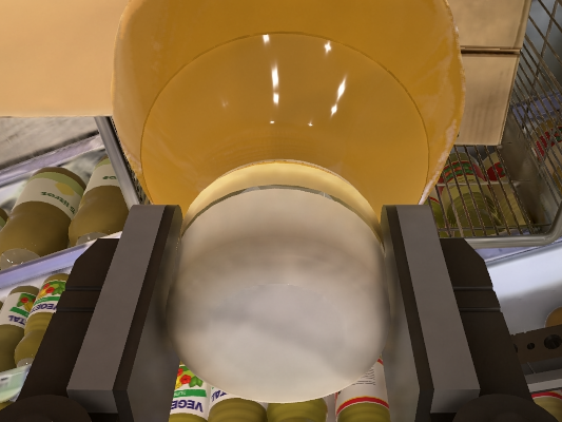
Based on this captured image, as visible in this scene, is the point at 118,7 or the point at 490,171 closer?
the point at 118,7

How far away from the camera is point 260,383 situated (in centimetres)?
9.8

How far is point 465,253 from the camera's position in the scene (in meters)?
0.098

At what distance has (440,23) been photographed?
12.8 centimetres

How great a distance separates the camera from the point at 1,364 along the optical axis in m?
1.217

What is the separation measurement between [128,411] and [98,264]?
0.088 feet

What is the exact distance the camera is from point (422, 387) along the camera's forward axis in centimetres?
7.4

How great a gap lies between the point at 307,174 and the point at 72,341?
0.038 meters

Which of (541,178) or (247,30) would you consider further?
(541,178)

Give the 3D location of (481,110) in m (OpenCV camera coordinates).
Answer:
(0.237, -0.119, 0.801)

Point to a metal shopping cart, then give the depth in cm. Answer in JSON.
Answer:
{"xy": [544, 208], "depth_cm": 87.3}

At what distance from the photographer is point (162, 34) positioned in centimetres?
12.1

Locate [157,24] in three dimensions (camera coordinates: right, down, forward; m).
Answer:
(-0.022, -0.033, 0.123)

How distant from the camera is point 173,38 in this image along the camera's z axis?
118mm

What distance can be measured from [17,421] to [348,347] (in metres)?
0.043

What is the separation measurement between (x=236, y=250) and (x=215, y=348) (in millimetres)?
18

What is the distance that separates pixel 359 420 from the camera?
90.0cm

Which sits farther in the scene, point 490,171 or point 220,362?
point 490,171
